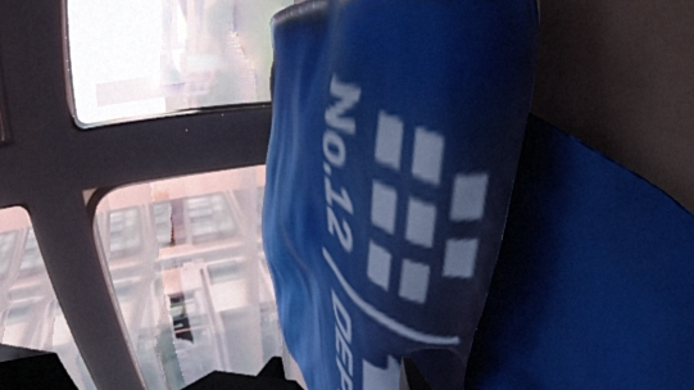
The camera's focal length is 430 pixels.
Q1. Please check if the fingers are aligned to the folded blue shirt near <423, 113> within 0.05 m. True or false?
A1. false

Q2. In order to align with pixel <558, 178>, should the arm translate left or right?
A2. right

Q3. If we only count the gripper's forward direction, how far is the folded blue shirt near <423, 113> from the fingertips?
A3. around 68 mm

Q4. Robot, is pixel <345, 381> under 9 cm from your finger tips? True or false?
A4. false

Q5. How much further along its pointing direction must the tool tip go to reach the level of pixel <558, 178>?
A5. around 49 mm

